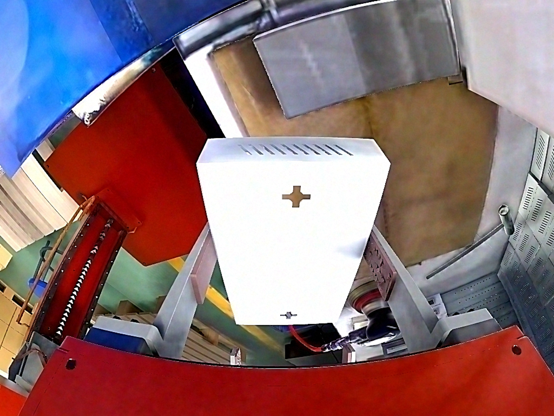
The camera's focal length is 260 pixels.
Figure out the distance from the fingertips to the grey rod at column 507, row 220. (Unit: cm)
approx. 42 centimetres
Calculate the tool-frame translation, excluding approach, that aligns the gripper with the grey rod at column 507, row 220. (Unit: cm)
39 centimetres to the right and 7 centimetres down
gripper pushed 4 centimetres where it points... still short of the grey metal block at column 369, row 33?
yes
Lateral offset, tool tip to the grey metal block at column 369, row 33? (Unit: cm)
6 centimetres to the right
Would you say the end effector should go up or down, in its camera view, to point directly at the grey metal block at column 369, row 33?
up
